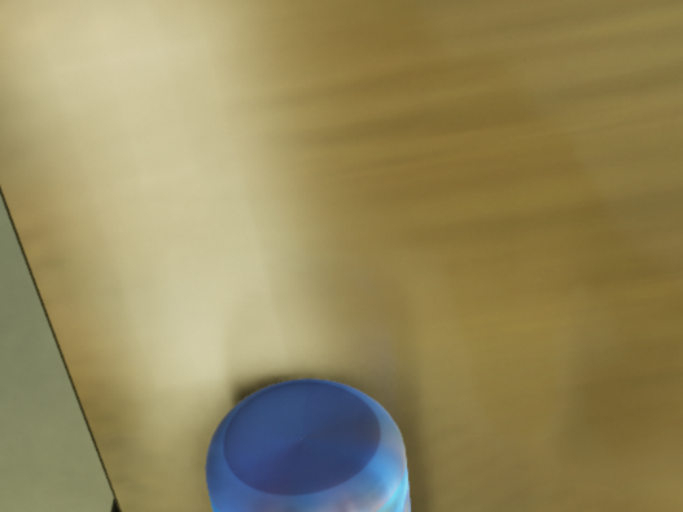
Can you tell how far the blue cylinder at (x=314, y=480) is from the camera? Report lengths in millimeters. 106mm
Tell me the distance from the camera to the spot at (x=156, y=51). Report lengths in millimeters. 98mm
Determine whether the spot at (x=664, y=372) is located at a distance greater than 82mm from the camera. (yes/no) yes
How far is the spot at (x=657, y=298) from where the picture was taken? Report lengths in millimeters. 118mm
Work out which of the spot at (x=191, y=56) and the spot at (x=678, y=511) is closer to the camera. the spot at (x=191, y=56)
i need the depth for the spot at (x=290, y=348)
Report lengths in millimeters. 120mm
